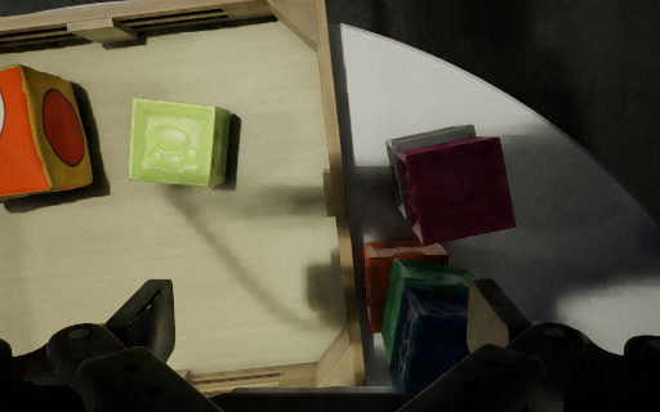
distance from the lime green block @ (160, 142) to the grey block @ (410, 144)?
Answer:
6.5 in
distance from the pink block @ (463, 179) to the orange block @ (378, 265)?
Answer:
3.7 in
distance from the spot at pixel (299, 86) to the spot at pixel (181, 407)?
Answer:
13.6 in
